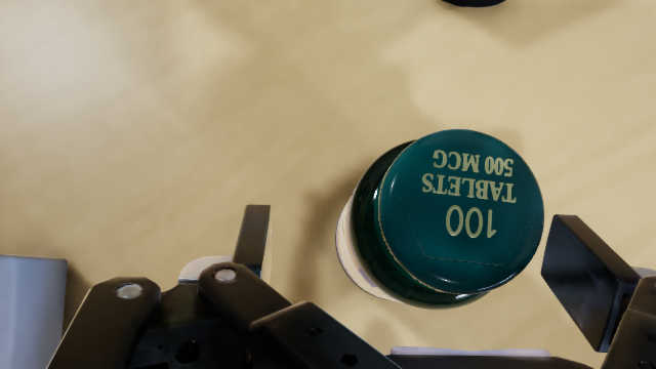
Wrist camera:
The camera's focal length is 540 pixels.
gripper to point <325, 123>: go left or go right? left
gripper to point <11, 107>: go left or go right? left
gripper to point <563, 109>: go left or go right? right
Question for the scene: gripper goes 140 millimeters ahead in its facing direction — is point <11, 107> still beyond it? no
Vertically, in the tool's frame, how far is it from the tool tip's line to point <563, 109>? 14 millimeters up
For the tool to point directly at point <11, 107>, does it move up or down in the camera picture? up
